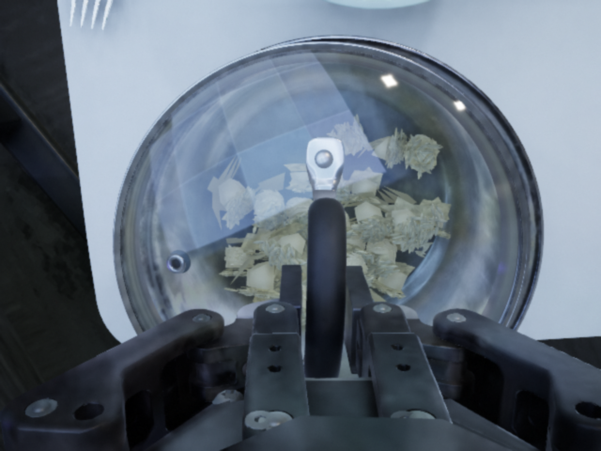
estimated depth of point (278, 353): 12.3 centimeters
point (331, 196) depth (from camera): 20.2 centimeters
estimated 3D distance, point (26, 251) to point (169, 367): 97.5 centimeters
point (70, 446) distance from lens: 10.6 centimeters
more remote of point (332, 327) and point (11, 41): point (11, 41)
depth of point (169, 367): 14.5 centimeters
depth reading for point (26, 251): 101.2 centimeters
